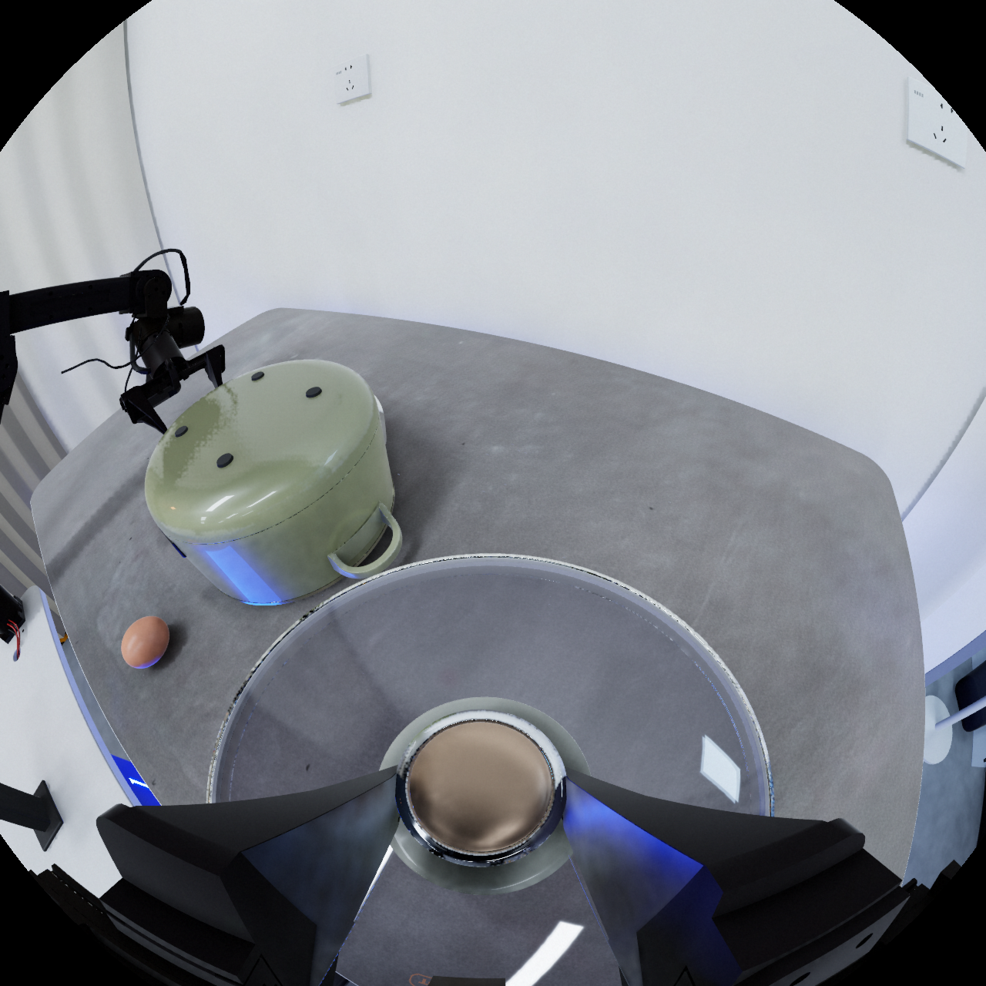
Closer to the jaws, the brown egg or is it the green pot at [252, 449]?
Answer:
green pot
